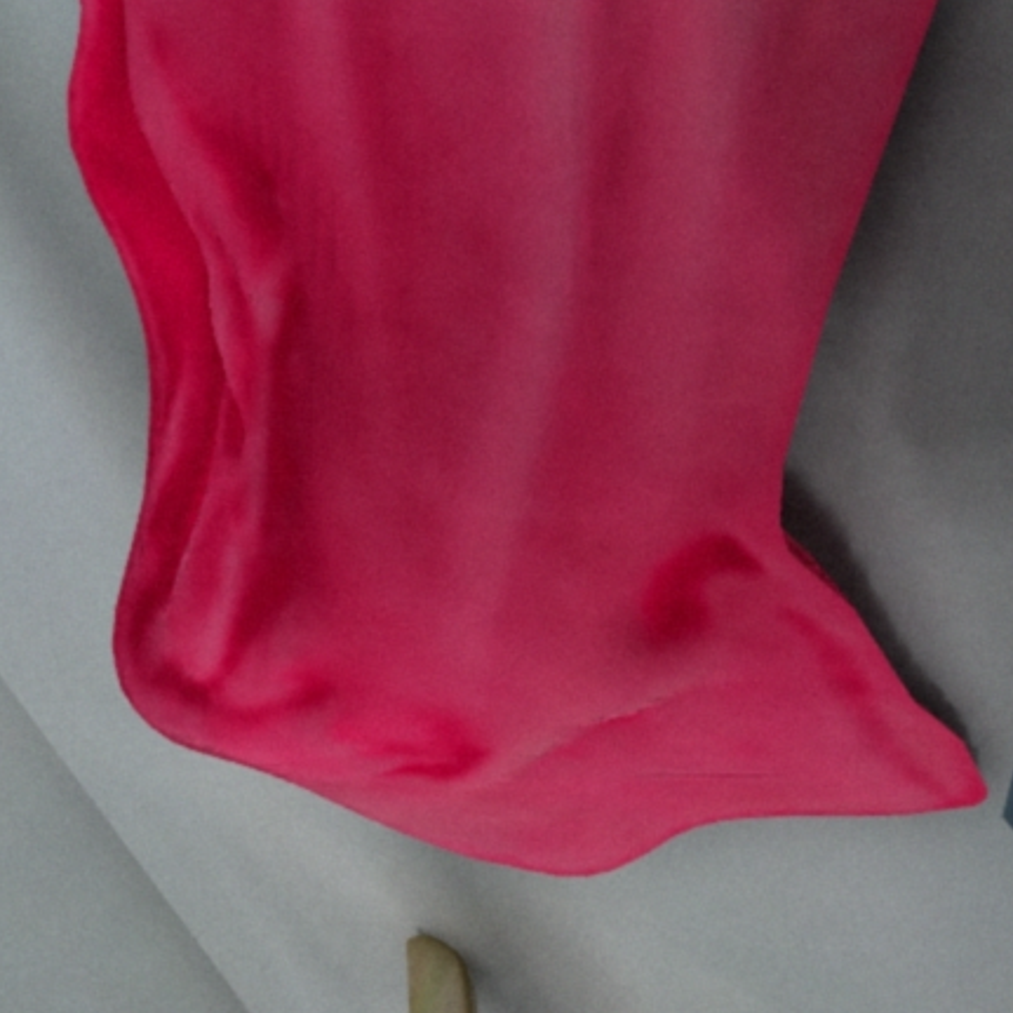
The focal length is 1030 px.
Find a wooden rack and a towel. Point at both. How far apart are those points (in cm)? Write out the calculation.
Wooden rack: at (431, 969), depth ≈ 31.2 cm
Towel: at (609, 330), depth ≈ 10.8 cm
Gap in the image plane ≈ 15.7 cm
Depth gap = 31.2 - 10.8 = 20.4 cm
Total distance = √(gap in the image plane² + depth gap²) = √(15.7² + 20.4²) = 25.7 cm
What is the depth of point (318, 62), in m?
0.113
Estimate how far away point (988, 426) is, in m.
0.112
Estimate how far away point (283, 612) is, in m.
0.138
